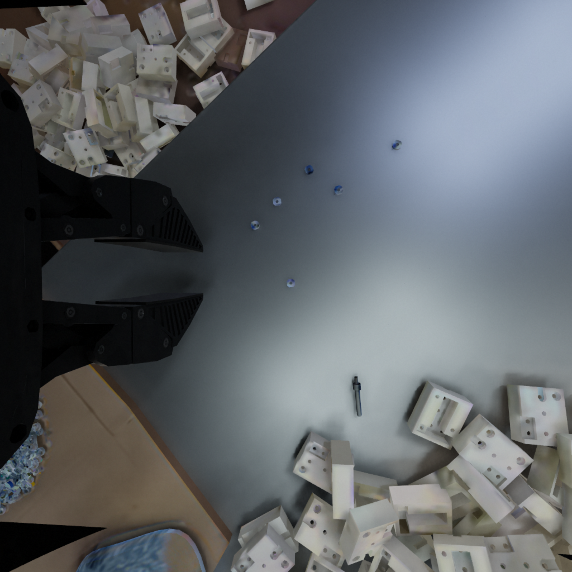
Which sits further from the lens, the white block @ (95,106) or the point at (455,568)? It's the white block @ (95,106).
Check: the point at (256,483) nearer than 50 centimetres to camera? Yes.
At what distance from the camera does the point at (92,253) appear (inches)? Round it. Around 10 inches.
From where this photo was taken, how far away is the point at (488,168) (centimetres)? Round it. It's about 21 centimetres away.
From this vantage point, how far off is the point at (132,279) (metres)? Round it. Maybe 0.25 metres.
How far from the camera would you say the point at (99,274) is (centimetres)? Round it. It's roughly 25 centimetres from the lens.
